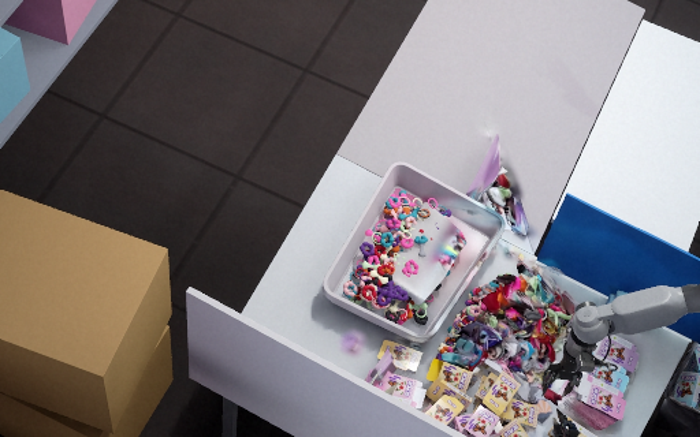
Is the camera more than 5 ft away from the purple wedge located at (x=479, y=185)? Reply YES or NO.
YES

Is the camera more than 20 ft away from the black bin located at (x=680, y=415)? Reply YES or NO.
NO

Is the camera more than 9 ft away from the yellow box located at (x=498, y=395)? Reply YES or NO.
YES

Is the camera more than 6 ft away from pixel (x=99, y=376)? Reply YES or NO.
YES

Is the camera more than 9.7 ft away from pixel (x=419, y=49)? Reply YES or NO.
YES

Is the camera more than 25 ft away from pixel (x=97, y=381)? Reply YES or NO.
NO

